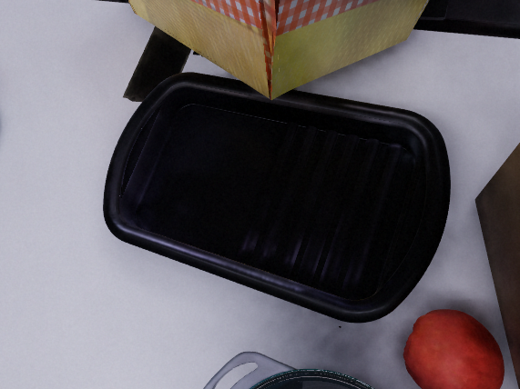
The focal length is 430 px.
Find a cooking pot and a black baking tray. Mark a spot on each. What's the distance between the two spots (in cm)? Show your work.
Cooking pot: pixel (267, 371), depth ≈ 22.9 cm
Black baking tray: pixel (292, 180), depth ≈ 33.7 cm
Offset across the image ≈ 11.5 cm
Depth offset = 33.7 - 22.9 = 10.8 cm
Total distance = sqrt(offset across the image^2 + depth offset^2) = sqrt(11.5^2 + 10.8^2) = 15.8 cm
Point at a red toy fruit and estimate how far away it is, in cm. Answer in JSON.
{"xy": [462, 377], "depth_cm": 23.3}
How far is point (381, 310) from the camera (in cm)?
26.8
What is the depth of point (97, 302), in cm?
35.9
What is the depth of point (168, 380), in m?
0.324
